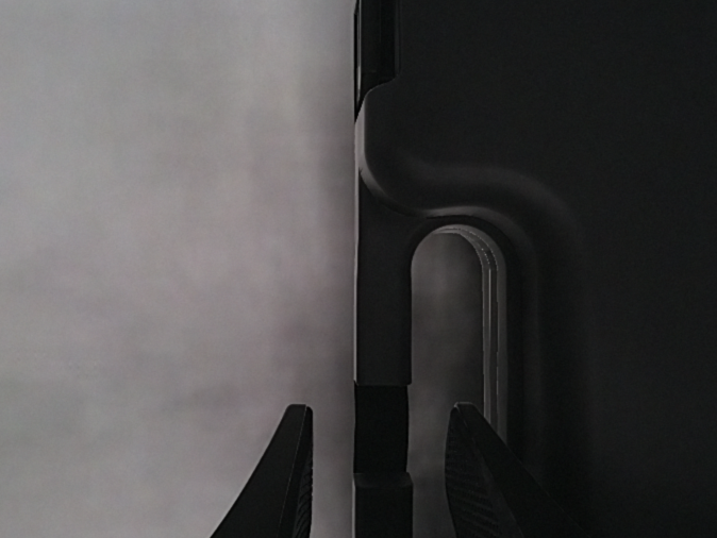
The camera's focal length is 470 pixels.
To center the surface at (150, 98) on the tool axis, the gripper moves 7.5 centimeters to the left and 7.1 centimeters up.
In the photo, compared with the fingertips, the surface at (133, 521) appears lower.
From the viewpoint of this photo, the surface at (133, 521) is 14.6 centimeters away.
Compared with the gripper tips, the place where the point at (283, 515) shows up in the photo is lower.
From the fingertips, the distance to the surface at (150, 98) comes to 12.9 centimeters.
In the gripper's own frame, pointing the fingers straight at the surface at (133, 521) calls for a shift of 7.5 centimeters to the left and 5.1 centimeters down.
